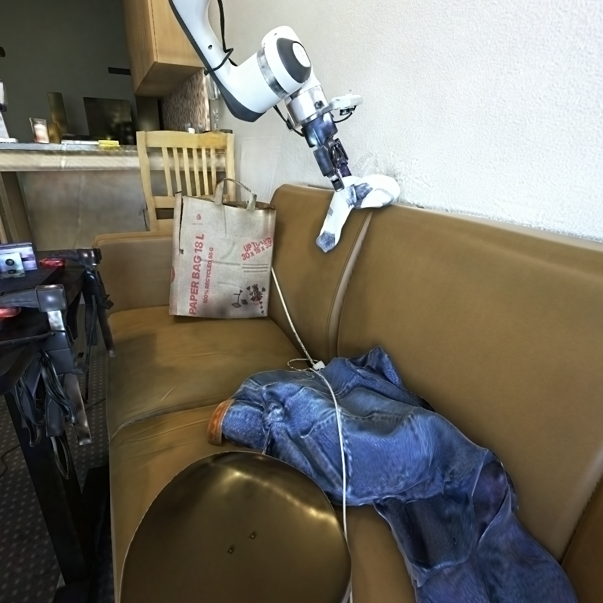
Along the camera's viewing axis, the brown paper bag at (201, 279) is 1105 mm out.
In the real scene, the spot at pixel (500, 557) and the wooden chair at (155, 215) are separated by 1937 mm, point to point.
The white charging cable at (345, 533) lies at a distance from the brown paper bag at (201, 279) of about 798 mm.
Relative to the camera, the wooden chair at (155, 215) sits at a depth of 1932 mm.
